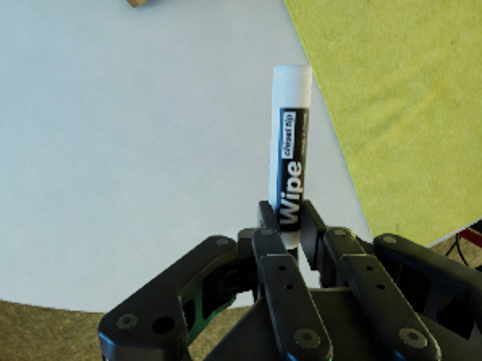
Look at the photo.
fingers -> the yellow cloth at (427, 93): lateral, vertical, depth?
189 millimetres to the right, 54 millimetres up and 192 millimetres forward.
